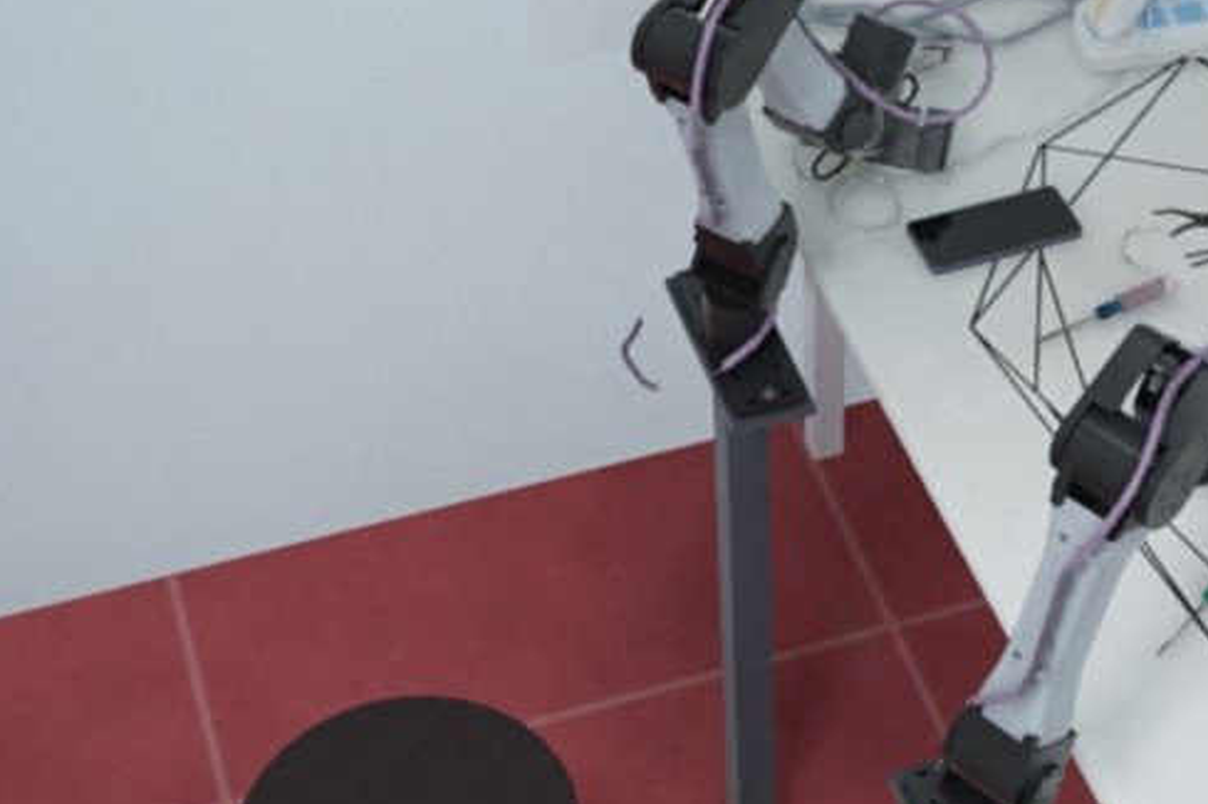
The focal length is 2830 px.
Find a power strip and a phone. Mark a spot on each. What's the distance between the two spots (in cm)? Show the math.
Power strip: at (1177, 23), depth ≈ 293.1 cm
Phone: at (988, 243), depth ≈ 272.4 cm
Gap in the image plane ≈ 31.6 cm
Depth gap = 293.1 - 272.4 = 20.7 cm
Straight-line distance = sqrt(gap in the image plane^2 + depth gap^2) = sqrt(31.6^2 + 20.7^2) = 37.8 cm
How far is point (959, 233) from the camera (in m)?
2.73
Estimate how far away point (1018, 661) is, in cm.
210.0
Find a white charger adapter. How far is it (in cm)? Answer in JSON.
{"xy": [1105, 8], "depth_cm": 290.0}
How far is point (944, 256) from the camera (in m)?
2.71
